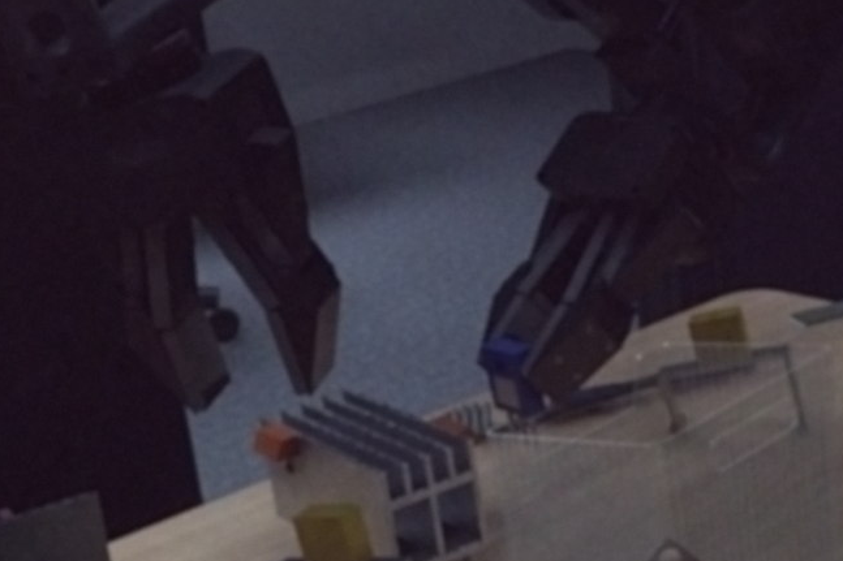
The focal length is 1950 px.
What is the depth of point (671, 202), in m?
0.88
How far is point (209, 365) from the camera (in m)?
0.79
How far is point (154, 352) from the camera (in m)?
0.78
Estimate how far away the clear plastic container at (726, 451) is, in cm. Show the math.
Real span ≈ 12.9 cm
Edges: (508, 542), (838, 529)
Span in pixels = √((838 − 508)² + (542 − 529)²) = 330 px
Depth = focal length × real span / span in pixels = 1950 × 12.9 / 330 = 76.2 cm
